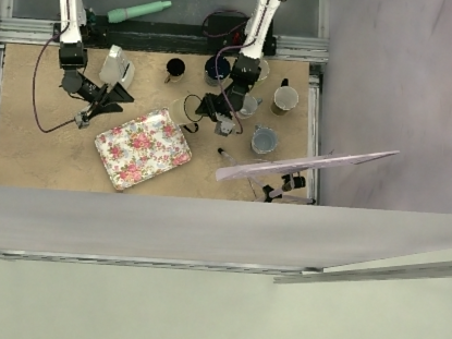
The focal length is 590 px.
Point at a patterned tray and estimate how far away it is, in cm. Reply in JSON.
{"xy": [141, 141], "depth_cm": 207.4}
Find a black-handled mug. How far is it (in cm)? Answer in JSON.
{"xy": [285, 97], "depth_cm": 207.6}
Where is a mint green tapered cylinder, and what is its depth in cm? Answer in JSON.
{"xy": [142, 11], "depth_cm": 210.4}
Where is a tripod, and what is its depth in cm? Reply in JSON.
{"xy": [221, 176], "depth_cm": 161.4}
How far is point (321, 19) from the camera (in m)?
2.15
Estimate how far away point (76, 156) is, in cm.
206.7
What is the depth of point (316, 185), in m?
2.09
